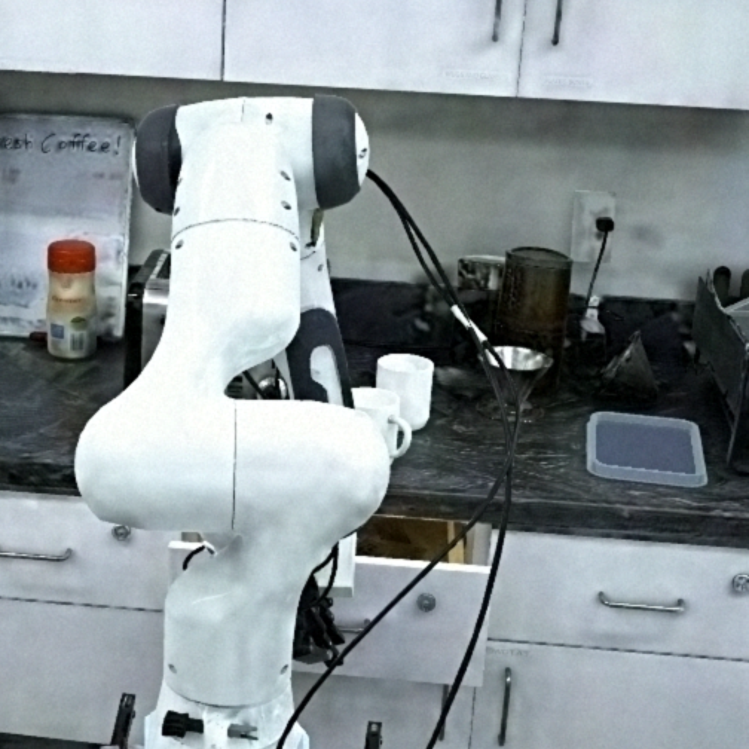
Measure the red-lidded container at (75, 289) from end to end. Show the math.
True span ≈ 18.2 cm
Endpoints: (72, 239), (72, 357)
Span in the image = 357 - 239 = 118 px
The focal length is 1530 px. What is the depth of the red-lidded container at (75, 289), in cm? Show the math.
Distance from the camera = focal length · true span / span in the image = 1530 · 18.2 / 118 = 236.0 cm
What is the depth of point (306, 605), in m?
1.68
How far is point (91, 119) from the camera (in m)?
2.44
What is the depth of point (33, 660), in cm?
209.5
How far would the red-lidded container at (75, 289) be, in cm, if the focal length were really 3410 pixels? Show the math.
Distance from the camera = focal length · true span / span in the image = 3410 · 18.2 / 118 = 525.9 cm
